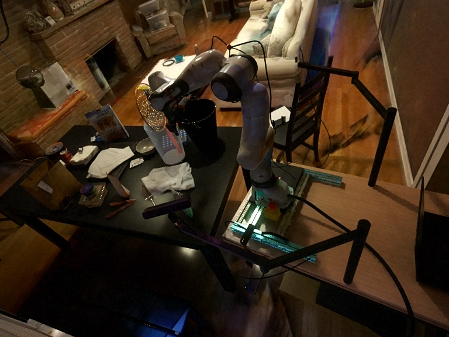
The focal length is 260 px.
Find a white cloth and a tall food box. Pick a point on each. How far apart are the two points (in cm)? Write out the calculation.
White cloth: pixel (103, 158), depth ≈ 187.0 cm
Tall food box: pixel (110, 134), depth ≈ 208.9 cm
Offset across the image ≈ 20.6 cm
Depth offset = 208.9 - 187.0 = 21.9 cm
Total distance = √(offset across the image² + depth offset²) = √(20.6² + 21.9²) = 30.1 cm
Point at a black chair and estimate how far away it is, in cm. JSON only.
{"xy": [297, 134], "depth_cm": 218.3}
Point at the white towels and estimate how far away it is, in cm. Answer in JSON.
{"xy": [186, 174], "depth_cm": 165.6}
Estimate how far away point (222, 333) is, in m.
1.690
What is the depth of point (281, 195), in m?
1.281
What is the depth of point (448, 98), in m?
1.569
